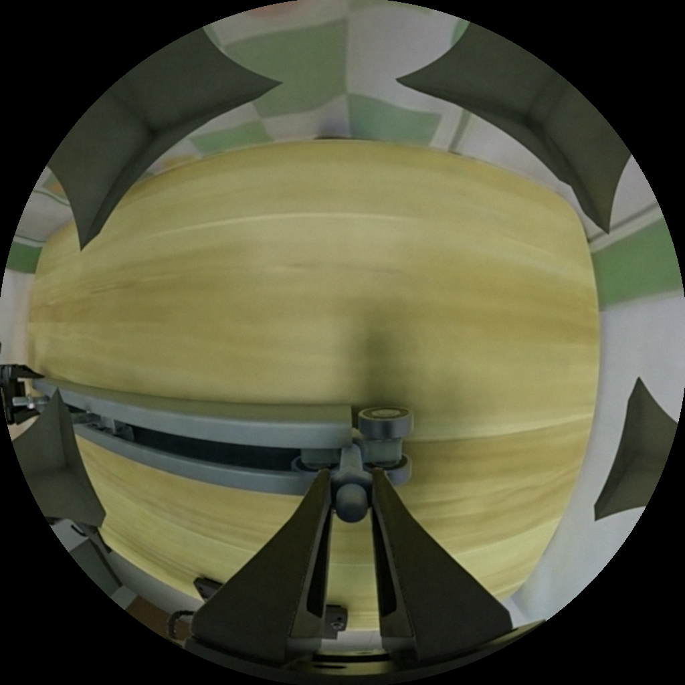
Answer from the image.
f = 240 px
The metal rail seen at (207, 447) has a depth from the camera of 16.8 cm.
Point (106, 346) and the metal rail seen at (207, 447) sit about 17.3 cm from each other.
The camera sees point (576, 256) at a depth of 16.9 cm.
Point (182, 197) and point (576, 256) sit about 44.6 cm from each other.
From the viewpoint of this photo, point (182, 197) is 17.8 cm away.
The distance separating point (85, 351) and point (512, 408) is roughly 47.9 cm.
